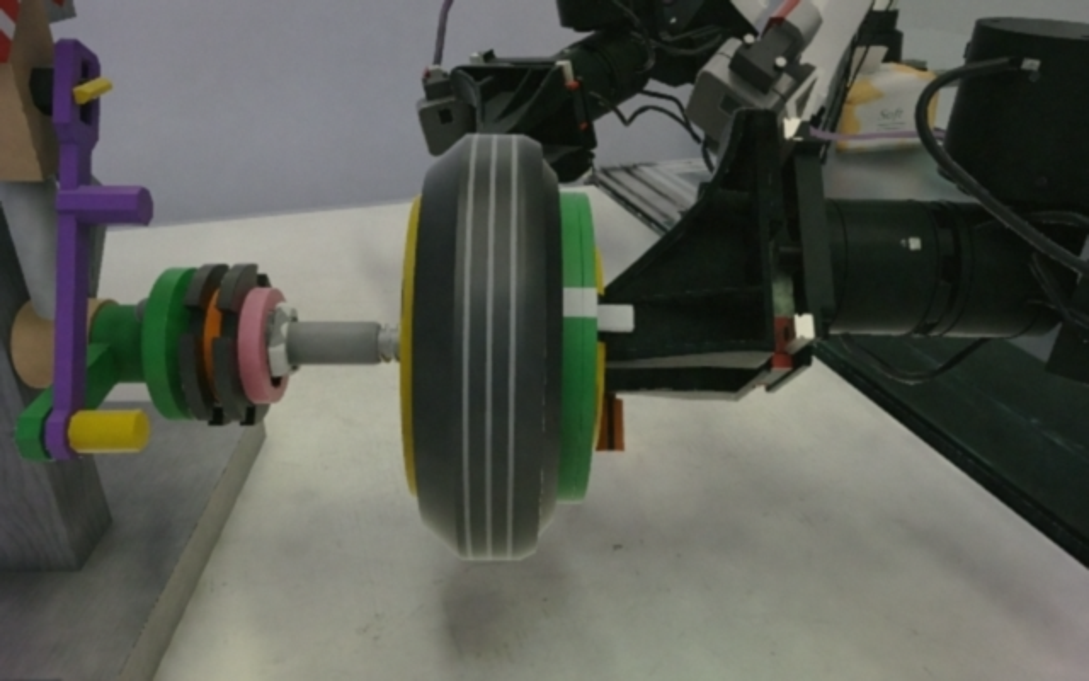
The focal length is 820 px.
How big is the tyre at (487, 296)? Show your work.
Real size ≈ 14.8 cm
Edge pixels: (487, 134), (487, 560)
Size in the image = 560 - 134 = 426 px
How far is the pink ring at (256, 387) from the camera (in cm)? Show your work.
Real size ≈ 4.6 cm
Edge pixels: (260, 287), (265, 403)
Size in the image = √((265 - 260)² + (403 - 287)²) = 116 px
Distance from the camera = focal length × real size / size in the image = 820 × 4.6 / 116 = 32.5 cm
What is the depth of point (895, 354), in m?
0.62
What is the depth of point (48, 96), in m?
0.28
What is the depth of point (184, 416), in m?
0.32
